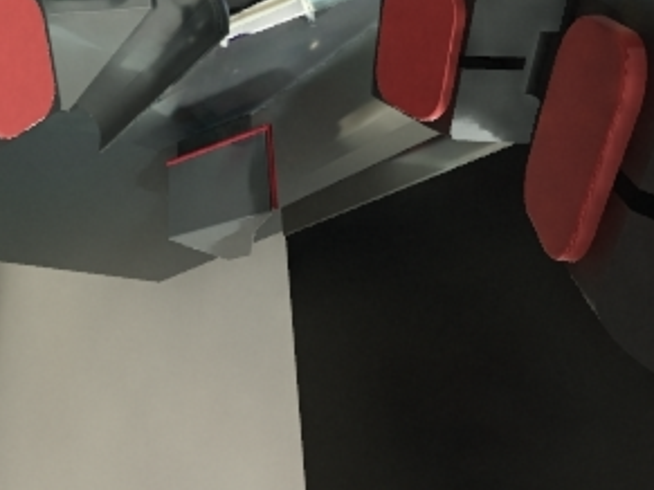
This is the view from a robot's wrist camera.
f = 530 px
I need to know which is nearer the camera, the spot at x=371, y=479 or the spot at x=1, y=385.
Answer:
the spot at x=371, y=479
Estimate how far from the lens the spot at x=621, y=468 is. A rough figure will do. Say it as you would aloud.
Answer:
twenty centimetres
From where this photo was taken, how far away is the spot at x=106, y=354? A rough figure will do. Say it as you would aloud.
Answer:
ninety-nine centimetres
How far is the spot at x=126, y=234 from where the picture was taken? A rough figure will do. Say it as you would aloud.
Answer:
sixty-two centimetres
How far apart are the spot at x=621, y=468 and the spot at x=122, y=178 in real space, point to point? A rough figure will do. Say it as you would aloud.
Answer:
forty-one centimetres
From where this photo was taken, how far away is the spot at x=122, y=178? A rough figure will do. Say it as you would aloud.
Answer:
forty-six centimetres
What's the 3D distance the spot at x=596, y=104 to the spot at x=106, y=354? A rough figure will do. Say it as you would aloud.
Answer:
one hundred five centimetres
The spot at x=596, y=104 is less than 10 centimetres from camera, true? Reply YES or NO.
Answer:
YES
